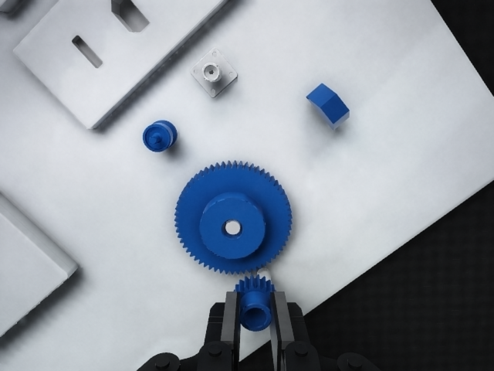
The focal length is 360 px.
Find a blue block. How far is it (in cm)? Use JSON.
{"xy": [327, 100], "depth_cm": 15.9}
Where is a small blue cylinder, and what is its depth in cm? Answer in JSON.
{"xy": [157, 137], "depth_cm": 16.9}
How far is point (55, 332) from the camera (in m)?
0.222
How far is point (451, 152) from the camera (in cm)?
19.1
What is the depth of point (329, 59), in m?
0.178
